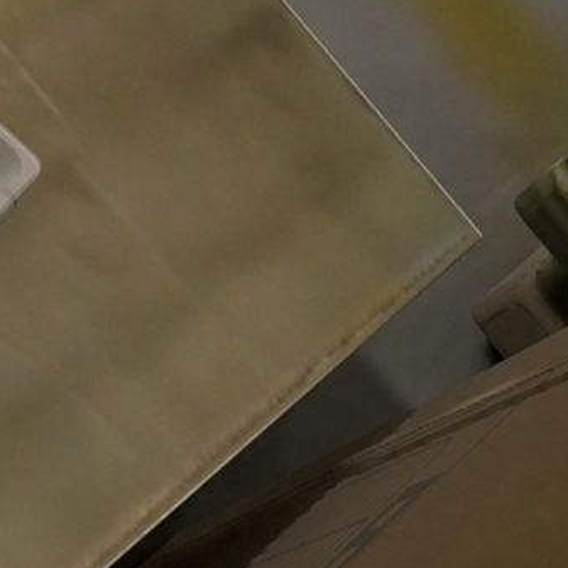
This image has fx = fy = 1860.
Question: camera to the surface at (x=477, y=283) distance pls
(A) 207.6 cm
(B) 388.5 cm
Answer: A

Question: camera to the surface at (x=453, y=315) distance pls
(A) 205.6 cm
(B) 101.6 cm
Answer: A

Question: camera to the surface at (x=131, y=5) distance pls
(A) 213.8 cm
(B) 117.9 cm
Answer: B

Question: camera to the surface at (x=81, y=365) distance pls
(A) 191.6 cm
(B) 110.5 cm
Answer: B

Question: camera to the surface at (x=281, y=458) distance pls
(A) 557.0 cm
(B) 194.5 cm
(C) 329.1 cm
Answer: B

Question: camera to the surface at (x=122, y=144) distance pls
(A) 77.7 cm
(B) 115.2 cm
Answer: B

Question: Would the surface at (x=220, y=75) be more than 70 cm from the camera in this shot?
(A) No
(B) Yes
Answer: B

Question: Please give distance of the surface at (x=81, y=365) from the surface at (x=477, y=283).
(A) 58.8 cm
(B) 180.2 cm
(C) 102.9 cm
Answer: C

